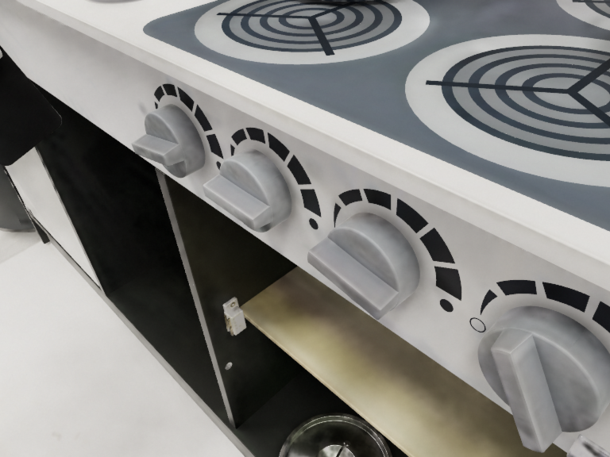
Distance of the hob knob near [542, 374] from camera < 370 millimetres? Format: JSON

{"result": true}

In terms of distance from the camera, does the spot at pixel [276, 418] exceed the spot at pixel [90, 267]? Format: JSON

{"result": false}

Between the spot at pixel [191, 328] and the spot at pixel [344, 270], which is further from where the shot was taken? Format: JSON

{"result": "spot at pixel [191, 328]"}

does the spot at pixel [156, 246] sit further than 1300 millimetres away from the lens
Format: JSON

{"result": false}

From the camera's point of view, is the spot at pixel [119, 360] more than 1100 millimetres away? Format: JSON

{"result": false}

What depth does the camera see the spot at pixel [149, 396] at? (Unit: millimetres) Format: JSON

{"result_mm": 682}

